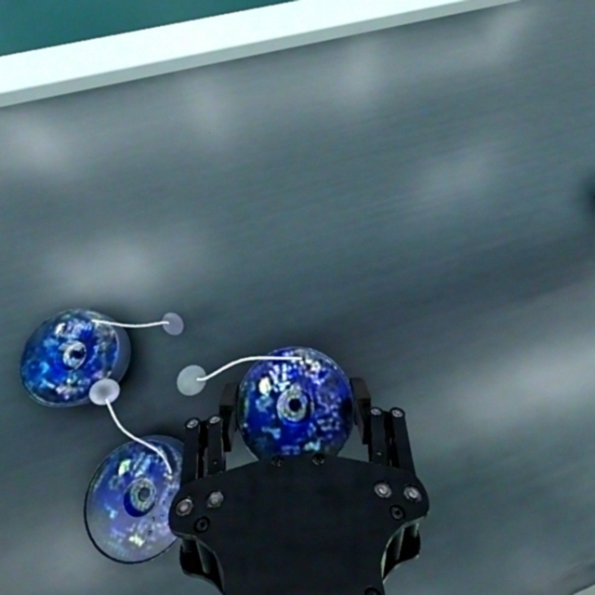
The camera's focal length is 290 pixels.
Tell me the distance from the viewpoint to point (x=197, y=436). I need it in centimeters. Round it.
About 13 centimeters.
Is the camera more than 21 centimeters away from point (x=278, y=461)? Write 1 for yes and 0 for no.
0
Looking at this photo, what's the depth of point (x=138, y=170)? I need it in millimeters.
About 259 millimeters from the camera.
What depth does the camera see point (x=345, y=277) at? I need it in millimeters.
Somewhere near 234 millimeters.
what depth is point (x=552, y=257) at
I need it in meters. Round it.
That's 0.24 meters.
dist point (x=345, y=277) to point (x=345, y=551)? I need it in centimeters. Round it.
Estimated: 18 centimeters.
